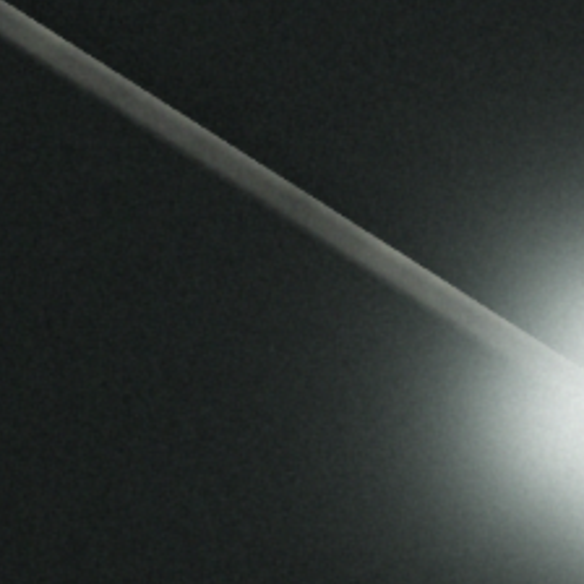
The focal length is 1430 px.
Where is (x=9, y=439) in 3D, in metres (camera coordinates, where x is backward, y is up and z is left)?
(-0.149, -0.015, 0.029)

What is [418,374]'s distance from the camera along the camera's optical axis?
0.491 ft

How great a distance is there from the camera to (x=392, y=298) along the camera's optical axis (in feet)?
0.499

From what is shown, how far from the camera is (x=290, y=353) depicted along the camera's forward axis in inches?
5.94

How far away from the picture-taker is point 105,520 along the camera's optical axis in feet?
0.481

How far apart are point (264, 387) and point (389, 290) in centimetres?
1.7

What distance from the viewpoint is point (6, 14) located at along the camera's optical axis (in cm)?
16.2

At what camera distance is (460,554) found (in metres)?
0.144

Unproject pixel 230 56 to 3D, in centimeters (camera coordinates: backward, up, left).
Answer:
(-16.2, 2.6, 0.7)

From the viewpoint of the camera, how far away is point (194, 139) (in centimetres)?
15.8

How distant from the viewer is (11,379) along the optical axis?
15.1 centimetres

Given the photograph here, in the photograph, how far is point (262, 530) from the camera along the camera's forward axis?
5.74 inches

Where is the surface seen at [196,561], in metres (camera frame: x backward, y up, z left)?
(-0.145, -0.028, 0.010)
